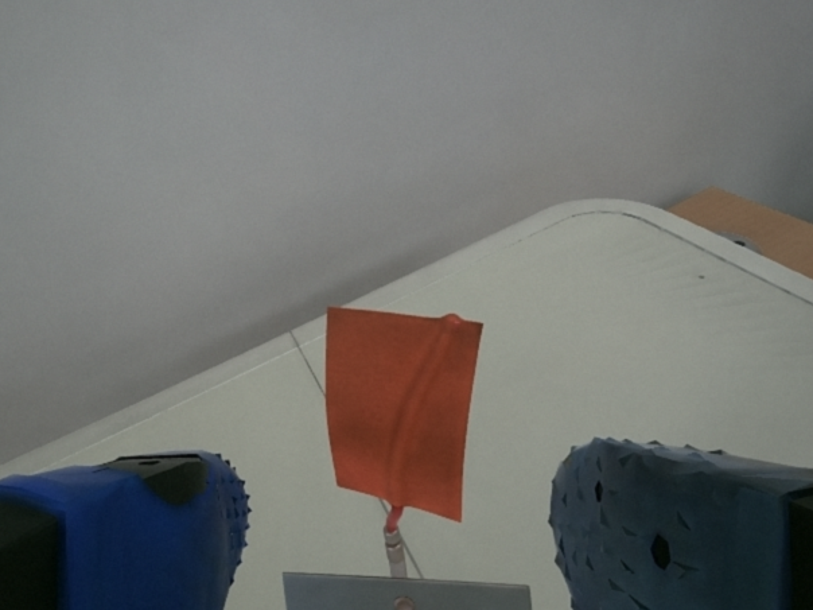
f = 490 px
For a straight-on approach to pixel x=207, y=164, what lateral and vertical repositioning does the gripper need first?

125 mm to the left and 78 mm up

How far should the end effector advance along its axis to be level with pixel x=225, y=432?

191 mm

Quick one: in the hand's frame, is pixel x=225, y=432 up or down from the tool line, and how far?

84 mm down

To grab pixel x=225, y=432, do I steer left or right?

Left

